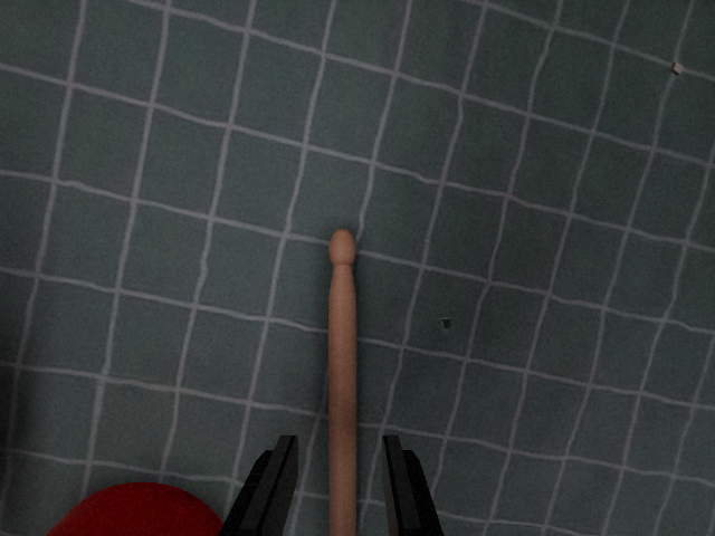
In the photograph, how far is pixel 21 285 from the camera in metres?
0.12

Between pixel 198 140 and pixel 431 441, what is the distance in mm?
213

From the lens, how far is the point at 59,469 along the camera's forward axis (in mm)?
126

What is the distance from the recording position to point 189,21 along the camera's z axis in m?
0.12

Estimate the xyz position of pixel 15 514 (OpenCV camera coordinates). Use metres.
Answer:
(-0.185, 0.133, 0.126)

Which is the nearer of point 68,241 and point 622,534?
point 68,241

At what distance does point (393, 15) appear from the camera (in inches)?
4.85

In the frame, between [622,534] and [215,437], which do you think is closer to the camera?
[215,437]

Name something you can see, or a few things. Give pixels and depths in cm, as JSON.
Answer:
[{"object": "wooden drumstick", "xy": [344, 238], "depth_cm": 11.6}]

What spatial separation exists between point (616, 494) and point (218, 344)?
261mm

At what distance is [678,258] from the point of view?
0.14 m

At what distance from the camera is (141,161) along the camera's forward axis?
0.12 m

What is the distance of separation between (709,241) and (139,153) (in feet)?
1.09

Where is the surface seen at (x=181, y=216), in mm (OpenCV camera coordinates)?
(-93, -27, 123)

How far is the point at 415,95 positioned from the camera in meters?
0.13

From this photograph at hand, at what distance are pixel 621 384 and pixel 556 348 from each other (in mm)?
50

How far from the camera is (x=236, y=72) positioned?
4.74 inches
